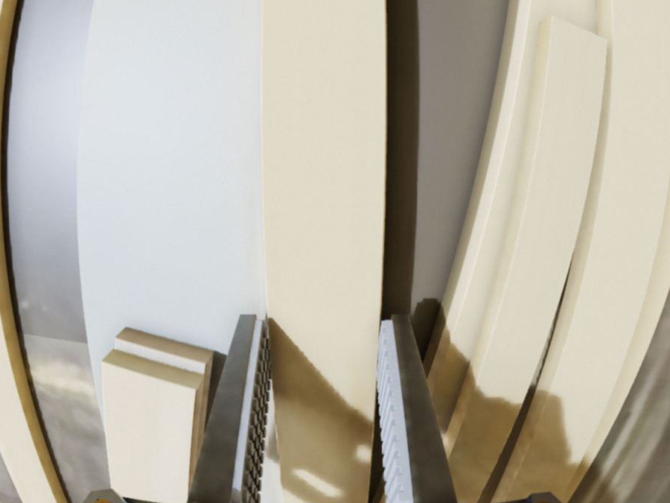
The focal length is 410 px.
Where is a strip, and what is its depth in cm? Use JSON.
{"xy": [314, 34], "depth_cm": 9.3}
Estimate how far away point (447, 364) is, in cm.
13.5
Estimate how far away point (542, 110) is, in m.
0.099
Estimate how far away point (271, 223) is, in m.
0.110
